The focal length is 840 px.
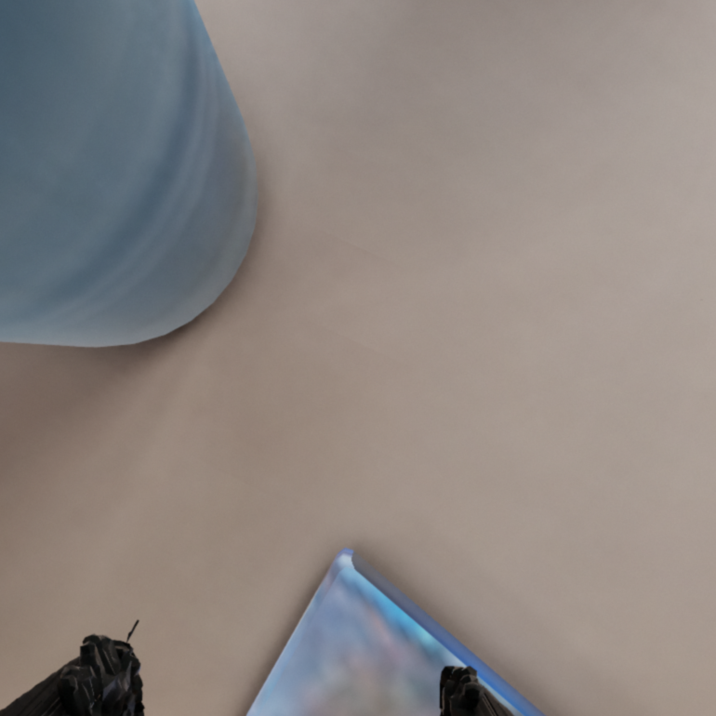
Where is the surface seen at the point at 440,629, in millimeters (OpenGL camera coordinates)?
(19, -64, -199)

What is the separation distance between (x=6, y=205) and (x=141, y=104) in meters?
0.025

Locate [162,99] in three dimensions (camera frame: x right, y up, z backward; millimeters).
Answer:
(-26, 34, -110)

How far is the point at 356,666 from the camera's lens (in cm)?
18.9

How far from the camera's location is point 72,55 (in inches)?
3.17

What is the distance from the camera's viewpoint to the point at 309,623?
0.622 ft

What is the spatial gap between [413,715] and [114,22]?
157 mm

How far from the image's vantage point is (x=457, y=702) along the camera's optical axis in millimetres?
82

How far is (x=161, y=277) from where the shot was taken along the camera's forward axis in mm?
152

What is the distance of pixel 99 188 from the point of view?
0.336 ft

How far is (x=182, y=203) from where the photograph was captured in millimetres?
137

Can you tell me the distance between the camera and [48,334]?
14.6cm

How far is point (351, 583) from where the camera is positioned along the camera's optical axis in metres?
0.189

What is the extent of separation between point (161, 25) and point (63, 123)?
1.04 inches

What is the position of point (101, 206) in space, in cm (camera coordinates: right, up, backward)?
(-3.3, 2.0, -10.7)
